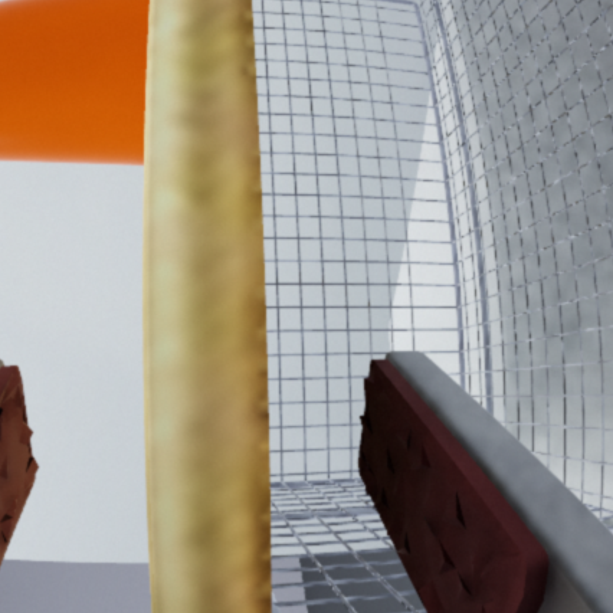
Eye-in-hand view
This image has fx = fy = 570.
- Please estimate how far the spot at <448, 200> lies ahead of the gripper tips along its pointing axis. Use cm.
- That'd be 25.9 cm.
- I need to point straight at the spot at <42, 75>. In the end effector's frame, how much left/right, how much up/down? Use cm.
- To center the spot at <42, 75> on the tool axis, the gripper moves 4.4 cm to the left and 5.8 cm up.
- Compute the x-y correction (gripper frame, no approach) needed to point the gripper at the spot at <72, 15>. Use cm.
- It's 3.6 cm to the left and 7.7 cm up.
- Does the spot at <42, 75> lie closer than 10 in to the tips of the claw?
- yep
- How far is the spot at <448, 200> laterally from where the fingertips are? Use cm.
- 15.4 cm to the right.
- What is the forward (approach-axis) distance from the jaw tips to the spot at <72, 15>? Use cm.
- That'd be 11.0 cm.
